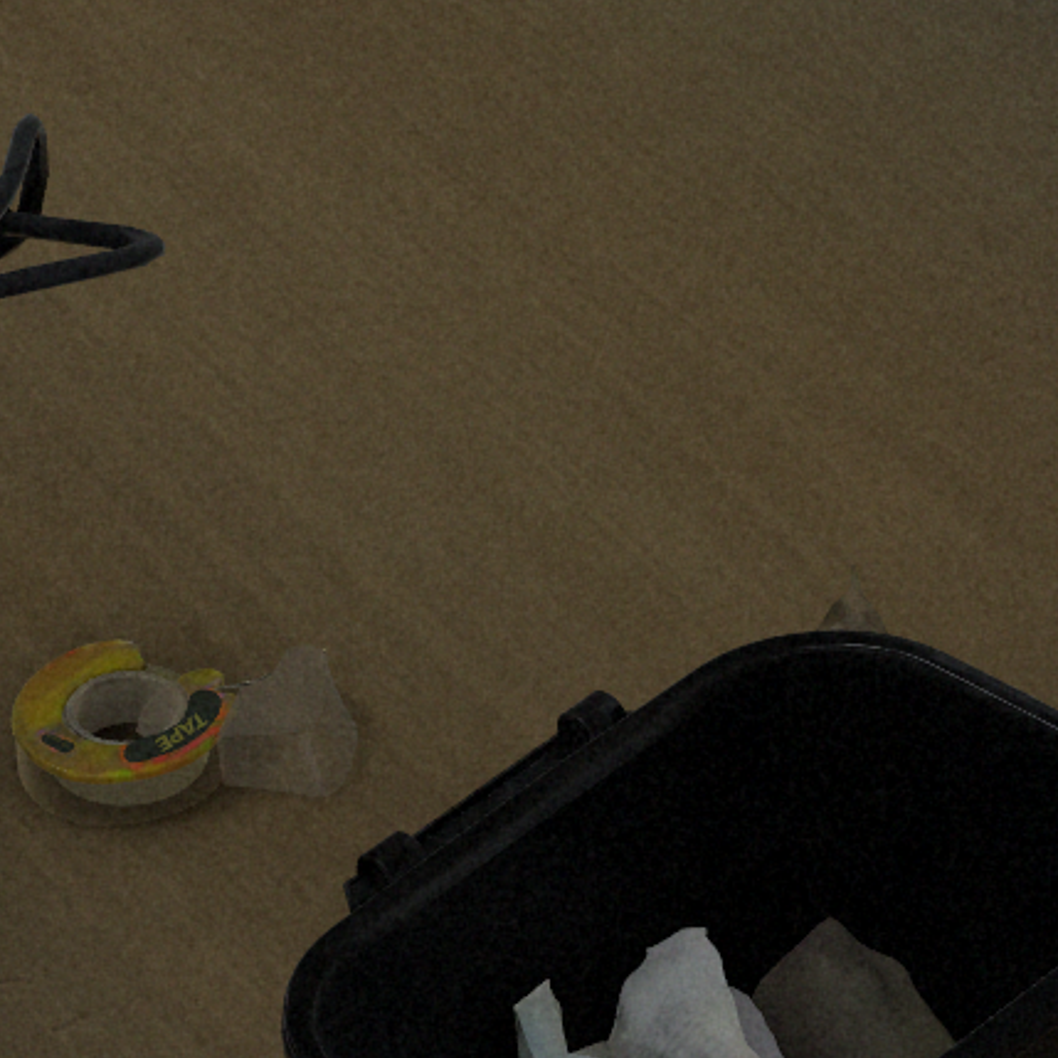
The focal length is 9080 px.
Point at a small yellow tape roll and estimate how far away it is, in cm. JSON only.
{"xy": [60, 704], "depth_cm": 221.4}
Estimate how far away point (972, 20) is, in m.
2.438
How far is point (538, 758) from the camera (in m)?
1.965
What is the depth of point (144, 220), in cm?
239.5
